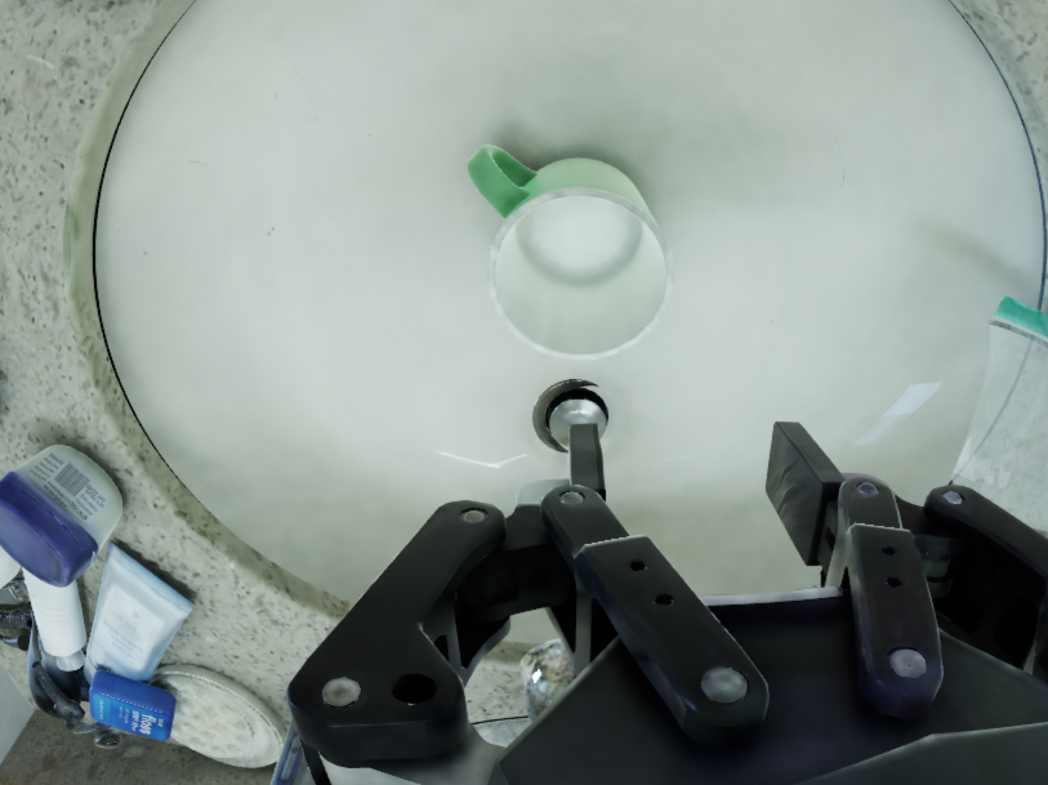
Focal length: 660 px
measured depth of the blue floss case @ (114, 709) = 0.283 meters.
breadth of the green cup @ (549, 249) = 0.070 meters.
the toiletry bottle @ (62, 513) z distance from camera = 0.223 meters.
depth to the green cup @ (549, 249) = 0.344 meters.
